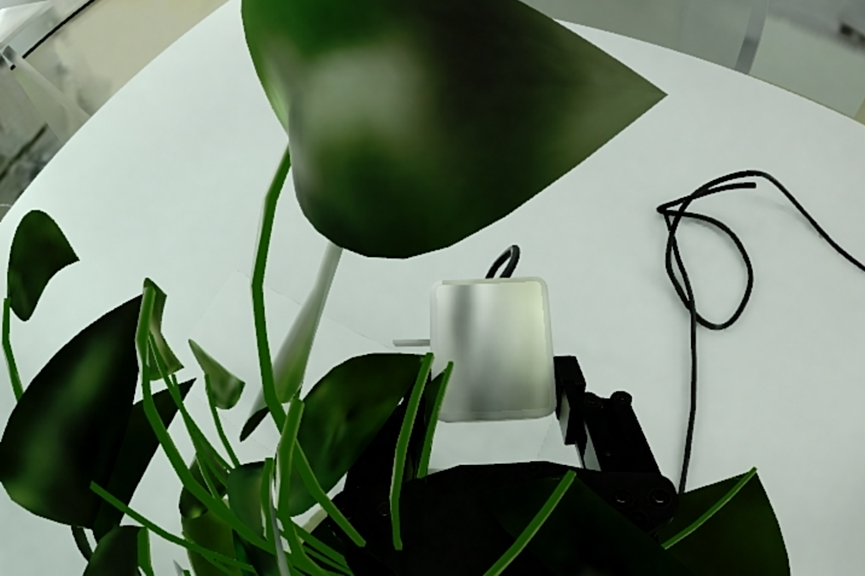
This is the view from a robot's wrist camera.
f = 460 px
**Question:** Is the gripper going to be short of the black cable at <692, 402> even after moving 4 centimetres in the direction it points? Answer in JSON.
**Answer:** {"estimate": true}

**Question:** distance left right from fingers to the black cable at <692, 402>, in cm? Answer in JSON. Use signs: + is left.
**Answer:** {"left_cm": -15.0}

